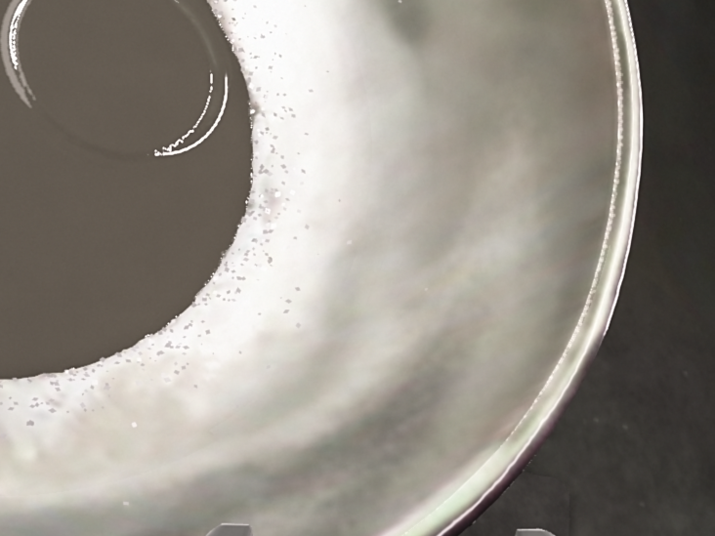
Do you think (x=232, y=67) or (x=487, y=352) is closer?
(x=487, y=352)

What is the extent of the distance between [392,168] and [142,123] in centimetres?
7.0

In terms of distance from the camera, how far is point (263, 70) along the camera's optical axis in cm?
39.8

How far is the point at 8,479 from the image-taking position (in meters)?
0.31

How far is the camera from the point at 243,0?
15.81 inches

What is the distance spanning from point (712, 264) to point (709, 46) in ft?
1.14

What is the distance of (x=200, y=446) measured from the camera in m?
0.33

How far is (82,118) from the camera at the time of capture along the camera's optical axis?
1.203 feet

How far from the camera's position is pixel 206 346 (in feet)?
1.16

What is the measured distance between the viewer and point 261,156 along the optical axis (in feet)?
1.28

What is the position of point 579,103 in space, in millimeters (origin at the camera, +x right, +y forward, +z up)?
(57, 351, 42)

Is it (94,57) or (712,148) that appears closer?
(94,57)

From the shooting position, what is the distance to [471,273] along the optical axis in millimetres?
349

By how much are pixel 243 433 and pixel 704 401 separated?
1416 mm

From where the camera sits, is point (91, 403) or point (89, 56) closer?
point (91, 403)

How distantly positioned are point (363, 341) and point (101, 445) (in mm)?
72

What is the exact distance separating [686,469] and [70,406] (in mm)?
1378

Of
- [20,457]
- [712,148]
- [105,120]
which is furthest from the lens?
[712,148]

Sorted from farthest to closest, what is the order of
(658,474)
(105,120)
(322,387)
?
1. (658,474)
2. (105,120)
3. (322,387)

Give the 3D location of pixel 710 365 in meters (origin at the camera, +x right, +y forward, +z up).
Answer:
(0.440, 1.694, -0.122)

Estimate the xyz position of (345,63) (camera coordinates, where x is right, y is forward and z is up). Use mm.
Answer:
(-4, 397, 59)

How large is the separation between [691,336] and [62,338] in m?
1.44

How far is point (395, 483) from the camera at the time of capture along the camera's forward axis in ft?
0.96
